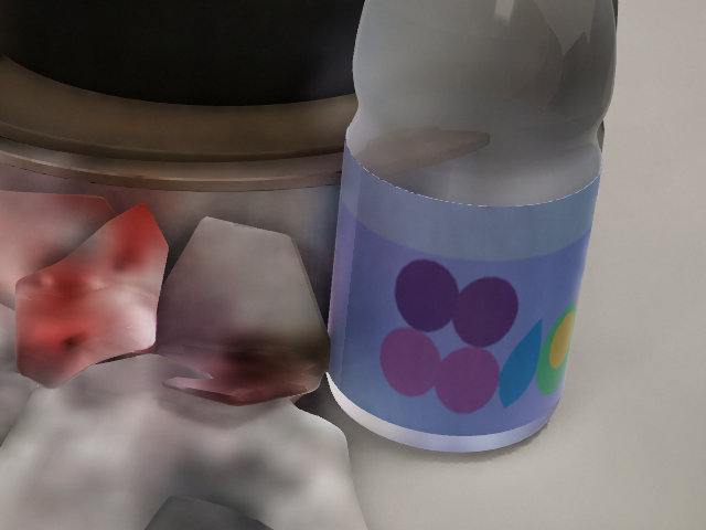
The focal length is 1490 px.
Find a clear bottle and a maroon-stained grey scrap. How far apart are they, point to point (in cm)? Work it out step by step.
Clear bottle: at (468, 277), depth ≈ 34.6 cm
Maroon-stained grey scrap: at (236, 316), depth ≈ 37.5 cm
Gap in the image plane ≈ 5.7 cm
Depth gap = 37.5 − 34.6 = 2.9 cm
Total distance = √(gap in the image plane² + depth gap²) = √(5.7² + 2.9²) = 6.4 cm
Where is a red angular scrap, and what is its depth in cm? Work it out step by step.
Pixel: (130, 252)
Edges: (15, 349), (166, 262)
Size in the image = √((166 − 15)² + (349 − 262)²) = 174 px
Actual size ≈ 4.1 cm
Depth = focal length × actual size ÷ size in the image = 1490 × 4.1 ÷ 174 = 35.1 cm
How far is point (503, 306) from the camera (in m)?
0.351
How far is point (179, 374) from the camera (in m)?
0.367
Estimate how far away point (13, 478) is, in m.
0.348
